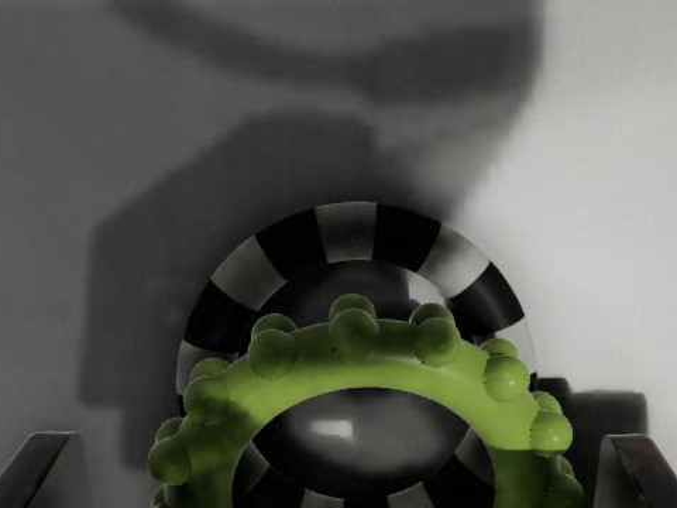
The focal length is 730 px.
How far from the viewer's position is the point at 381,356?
10.2 cm

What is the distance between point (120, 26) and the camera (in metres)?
0.125

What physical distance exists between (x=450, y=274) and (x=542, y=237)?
0.021 m

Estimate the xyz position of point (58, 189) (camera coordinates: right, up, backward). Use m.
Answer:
(-0.048, 0.011, -0.127)

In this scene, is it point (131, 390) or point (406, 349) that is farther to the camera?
point (131, 390)

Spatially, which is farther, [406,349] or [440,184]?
[440,184]

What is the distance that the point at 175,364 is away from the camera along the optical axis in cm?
12.9

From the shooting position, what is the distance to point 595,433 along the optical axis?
0.130 m

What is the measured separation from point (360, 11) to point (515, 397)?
0.227ft

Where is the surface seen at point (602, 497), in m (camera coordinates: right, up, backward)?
(0.040, -0.037, -0.109)

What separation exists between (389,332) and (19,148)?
2.84 inches

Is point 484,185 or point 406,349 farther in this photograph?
point 484,185

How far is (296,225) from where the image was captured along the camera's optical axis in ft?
0.388

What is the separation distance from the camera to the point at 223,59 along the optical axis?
126mm

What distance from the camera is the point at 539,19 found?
125mm

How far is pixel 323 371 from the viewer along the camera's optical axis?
4.05 inches

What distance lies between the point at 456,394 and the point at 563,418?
1.7 centimetres
